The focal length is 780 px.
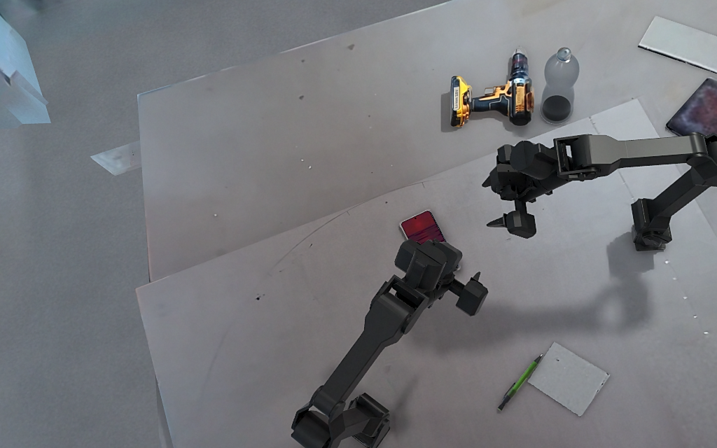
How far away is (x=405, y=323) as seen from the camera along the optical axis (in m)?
1.323

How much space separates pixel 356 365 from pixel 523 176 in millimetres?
487

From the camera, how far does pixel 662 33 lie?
6.567 ft

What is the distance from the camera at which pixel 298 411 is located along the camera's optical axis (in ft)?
4.405

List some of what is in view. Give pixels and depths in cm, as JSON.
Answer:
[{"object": "clear plastic bottle", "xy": [561, 79], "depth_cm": 178.3}, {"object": "green pencil", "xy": [520, 381], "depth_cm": 167.9}, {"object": "white cardboard strip", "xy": [669, 45], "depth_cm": 198.4}]

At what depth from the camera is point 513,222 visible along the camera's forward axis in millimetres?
1481

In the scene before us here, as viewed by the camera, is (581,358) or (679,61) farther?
(679,61)

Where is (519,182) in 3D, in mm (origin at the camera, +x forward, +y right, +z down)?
(1473, 303, -79)

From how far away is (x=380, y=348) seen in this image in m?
1.332

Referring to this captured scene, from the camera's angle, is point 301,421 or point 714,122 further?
point 714,122

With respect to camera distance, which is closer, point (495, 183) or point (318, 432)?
point (318, 432)

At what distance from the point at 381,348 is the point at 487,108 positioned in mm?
849

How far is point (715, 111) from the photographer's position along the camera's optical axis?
1891 mm

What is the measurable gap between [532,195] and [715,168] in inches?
12.69

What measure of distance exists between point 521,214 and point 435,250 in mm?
226

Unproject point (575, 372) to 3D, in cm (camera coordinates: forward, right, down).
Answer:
(167.8, 46.6, 32.0)

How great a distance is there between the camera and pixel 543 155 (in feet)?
4.544

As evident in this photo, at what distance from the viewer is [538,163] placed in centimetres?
139.2
